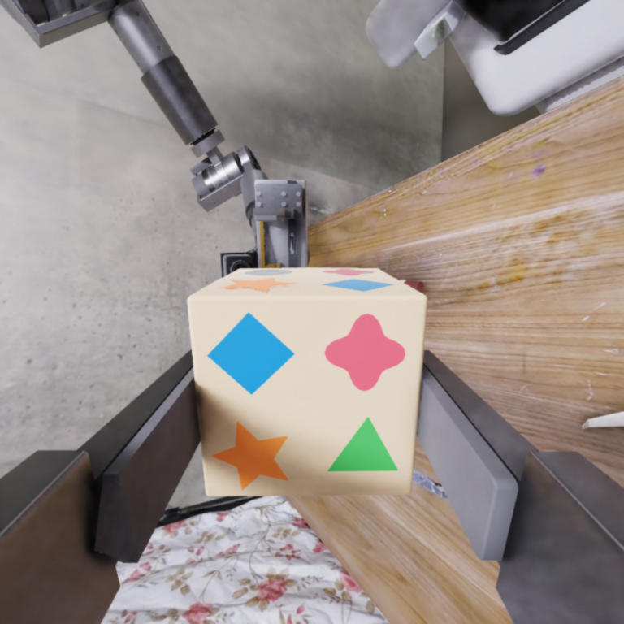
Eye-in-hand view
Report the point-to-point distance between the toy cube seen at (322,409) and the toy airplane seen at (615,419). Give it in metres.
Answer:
0.341
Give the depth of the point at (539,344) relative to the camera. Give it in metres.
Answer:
0.331
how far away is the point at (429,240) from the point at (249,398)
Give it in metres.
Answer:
0.454
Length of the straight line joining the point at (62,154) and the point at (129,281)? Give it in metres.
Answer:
0.330
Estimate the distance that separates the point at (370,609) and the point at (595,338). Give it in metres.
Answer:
0.586
